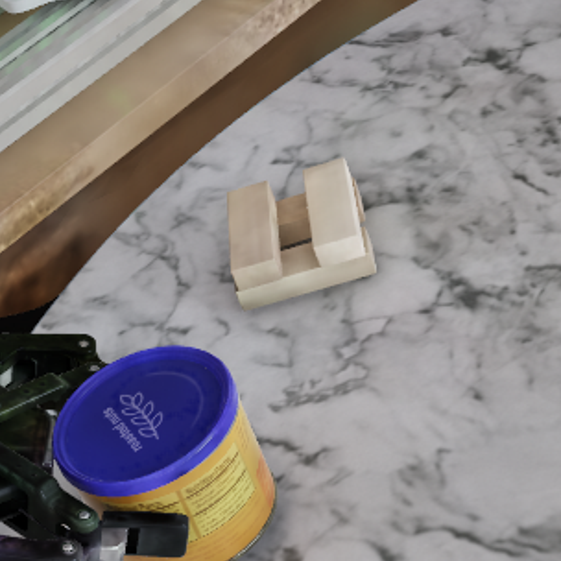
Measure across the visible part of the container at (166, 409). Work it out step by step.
Real size ≈ 8.6 cm
Edges: (57, 464), (232, 377)
Apparent size = sqrt((232 - 57)^2 + (464 - 377)^2) = 195 px
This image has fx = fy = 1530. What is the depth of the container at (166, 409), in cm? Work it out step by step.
Distance = focal length * real size / apparent size = 1530 * 8.6 / 195 = 67.5 cm
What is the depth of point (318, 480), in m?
0.71
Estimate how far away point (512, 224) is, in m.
0.81
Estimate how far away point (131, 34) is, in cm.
116.3
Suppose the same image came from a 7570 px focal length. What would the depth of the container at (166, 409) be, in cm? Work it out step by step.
Distance = focal length * real size / apparent size = 7570 * 8.6 / 195 = 333.9 cm
